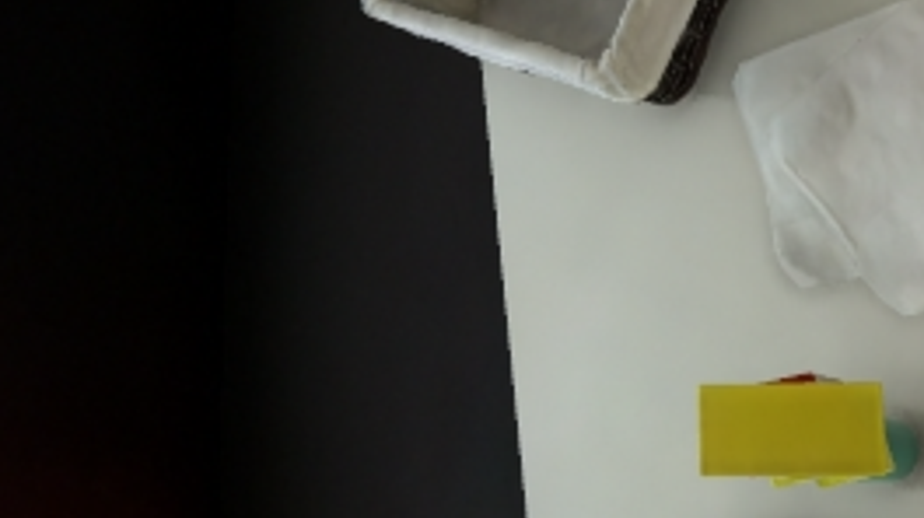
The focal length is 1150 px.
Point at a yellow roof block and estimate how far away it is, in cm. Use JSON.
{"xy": [740, 418], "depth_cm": 37.4}
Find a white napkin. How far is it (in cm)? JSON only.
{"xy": [757, 78], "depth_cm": 58.9}
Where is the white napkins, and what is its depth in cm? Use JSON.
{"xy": [922, 169], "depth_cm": 53.4}
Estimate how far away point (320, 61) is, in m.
1.12
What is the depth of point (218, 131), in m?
1.15
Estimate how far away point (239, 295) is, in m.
1.10
